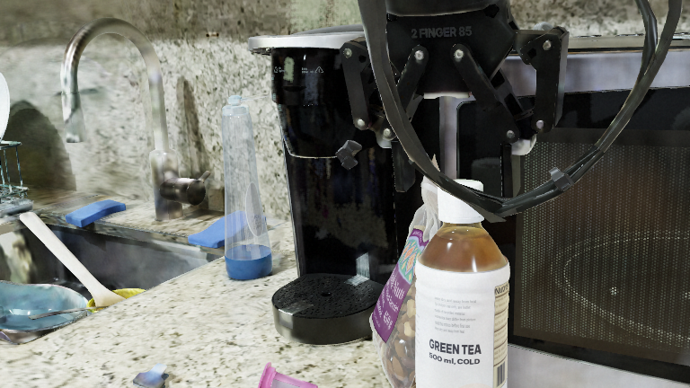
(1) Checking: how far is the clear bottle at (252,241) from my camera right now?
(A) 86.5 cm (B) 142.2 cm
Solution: (A) 86.5 cm
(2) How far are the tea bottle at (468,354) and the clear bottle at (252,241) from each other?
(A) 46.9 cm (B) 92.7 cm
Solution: (A) 46.9 cm
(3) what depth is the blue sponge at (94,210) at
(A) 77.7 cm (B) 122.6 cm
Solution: (B) 122.6 cm
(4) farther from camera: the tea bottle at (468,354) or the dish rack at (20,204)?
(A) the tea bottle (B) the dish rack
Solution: (B) the dish rack
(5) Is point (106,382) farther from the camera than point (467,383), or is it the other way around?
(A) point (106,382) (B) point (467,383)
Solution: (A) point (106,382)
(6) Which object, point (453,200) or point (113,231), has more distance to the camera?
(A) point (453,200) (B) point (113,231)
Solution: (B) point (113,231)
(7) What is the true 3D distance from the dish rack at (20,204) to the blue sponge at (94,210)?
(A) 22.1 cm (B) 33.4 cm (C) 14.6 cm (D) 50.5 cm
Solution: (A) 22.1 cm
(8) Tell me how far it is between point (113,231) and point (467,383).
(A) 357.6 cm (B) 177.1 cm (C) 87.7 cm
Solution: (C) 87.7 cm
